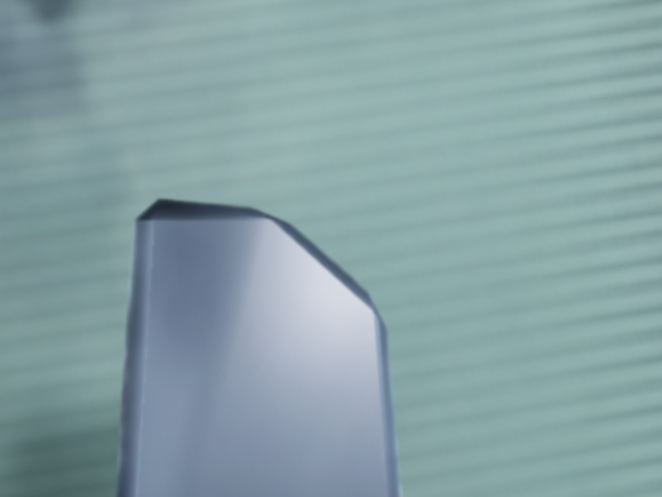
Measure the straight-line distance from the surface at (452, 247) to the surface at (99, 109). Round it. Write numbers in words.
ten centimetres
Along the viewing direction, how far away is the surface at (208, 140)? Round it. Write numbers in words.
twenty-three centimetres
Length of the straight line joining the surface at (168, 65) and the surface at (644, 55)? Round it. Write numbers in words.
thirteen centimetres
In this picture, how far from the camera is the surface at (644, 55)? Round it. Write numbers in words.
twenty-five centimetres
Tell me if the surface at (452, 247) is nearer to the camera than 50 centimetres.
yes
how far between the surface at (208, 140) and the surface at (175, 74)
Round it. Write numbers in words.
two centimetres
